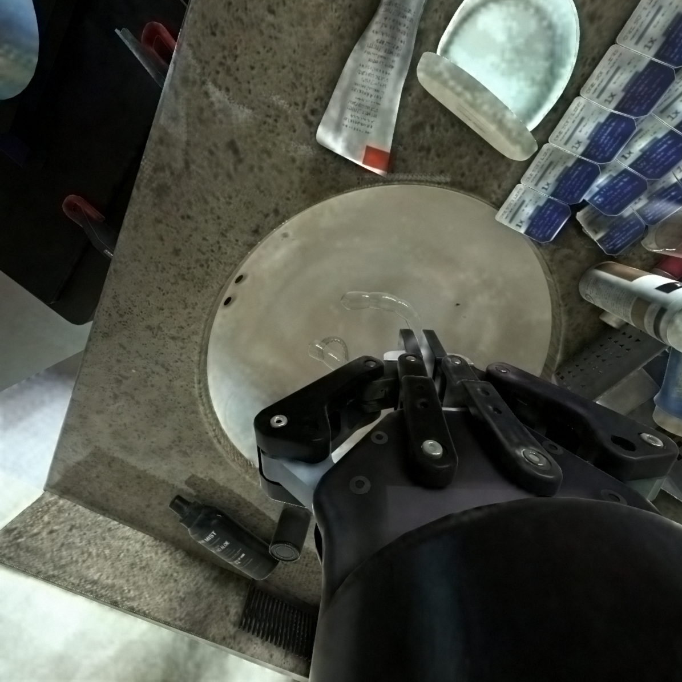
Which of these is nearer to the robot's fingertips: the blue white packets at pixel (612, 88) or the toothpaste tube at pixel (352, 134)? The toothpaste tube
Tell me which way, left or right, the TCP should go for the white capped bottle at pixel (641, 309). Right
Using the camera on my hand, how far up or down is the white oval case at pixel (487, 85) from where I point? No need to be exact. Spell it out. Up sixteen centimetres
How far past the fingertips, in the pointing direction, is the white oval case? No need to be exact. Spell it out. Seven centimetres
